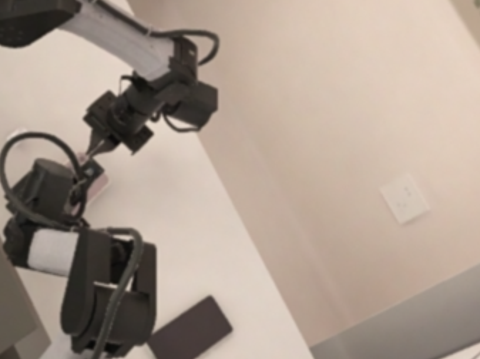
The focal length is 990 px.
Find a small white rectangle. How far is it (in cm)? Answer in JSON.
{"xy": [410, 205], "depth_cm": 202.7}
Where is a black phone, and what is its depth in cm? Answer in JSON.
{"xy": [205, 321], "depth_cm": 167.0}
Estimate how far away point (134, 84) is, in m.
1.454
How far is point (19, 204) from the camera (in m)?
1.305
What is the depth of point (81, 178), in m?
1.448
